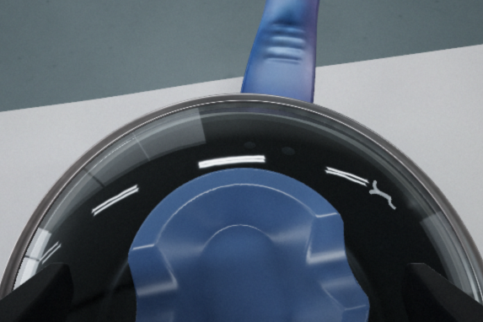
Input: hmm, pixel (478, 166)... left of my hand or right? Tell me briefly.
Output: To reach pixel (478, 166), the hand has to go right.
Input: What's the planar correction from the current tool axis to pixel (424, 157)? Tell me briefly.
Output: The gripper should go 127 millimeters right and 45 millimeters down.
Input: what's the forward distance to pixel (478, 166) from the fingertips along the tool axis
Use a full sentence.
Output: Looking down the gripper's axis, the fingertips are behind pixel (478, 166) by 154 millimeters.
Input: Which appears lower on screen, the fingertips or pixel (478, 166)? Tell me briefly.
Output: The fingertips are lower in the picture.
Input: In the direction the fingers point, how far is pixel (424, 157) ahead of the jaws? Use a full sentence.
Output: Projected onto the approach axis, the distance from the fingertips to pixel (424, 157) comes to 159 millimeters.
